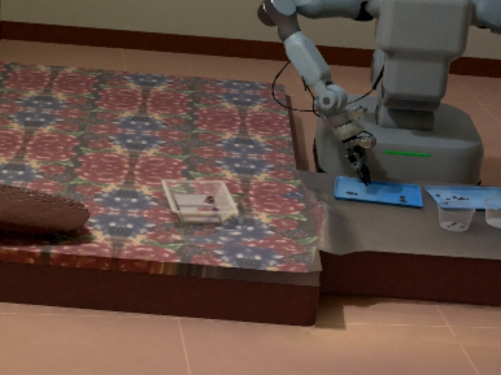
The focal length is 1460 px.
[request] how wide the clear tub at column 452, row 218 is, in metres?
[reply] Around 0.10 meters across.
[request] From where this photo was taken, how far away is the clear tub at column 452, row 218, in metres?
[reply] Roughly 4.50 meters.
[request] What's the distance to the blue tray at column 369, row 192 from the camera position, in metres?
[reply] Around 4.81 meters.
